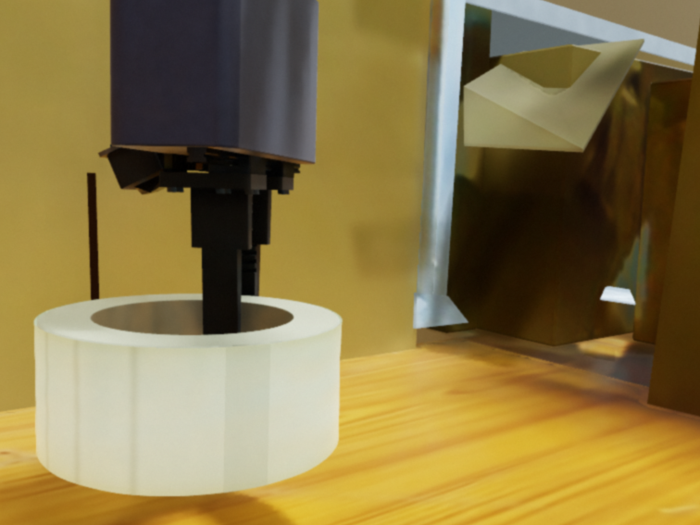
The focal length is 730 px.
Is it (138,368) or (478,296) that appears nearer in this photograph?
(138,368)

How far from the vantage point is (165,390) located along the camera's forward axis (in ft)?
0.74

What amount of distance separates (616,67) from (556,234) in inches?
6.14

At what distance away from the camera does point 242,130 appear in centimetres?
25.4

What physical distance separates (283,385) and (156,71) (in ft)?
0.37

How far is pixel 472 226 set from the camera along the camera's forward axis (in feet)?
2.39

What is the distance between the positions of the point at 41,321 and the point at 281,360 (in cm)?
9.0

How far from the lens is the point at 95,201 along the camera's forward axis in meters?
0.47

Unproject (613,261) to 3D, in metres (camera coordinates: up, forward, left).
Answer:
(0.001, 0.717, -0.260)

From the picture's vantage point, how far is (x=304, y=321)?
27.5cm

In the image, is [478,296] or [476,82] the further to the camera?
[478,296]

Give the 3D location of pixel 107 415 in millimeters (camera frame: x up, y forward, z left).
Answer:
(-48, 229, 76)

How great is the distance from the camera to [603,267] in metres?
0.71

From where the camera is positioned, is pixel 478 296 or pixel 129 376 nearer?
pixel 129 376

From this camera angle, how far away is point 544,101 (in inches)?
25.29

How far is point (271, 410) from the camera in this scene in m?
0.24

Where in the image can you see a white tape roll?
[187,401]

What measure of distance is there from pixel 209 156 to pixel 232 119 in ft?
0.05
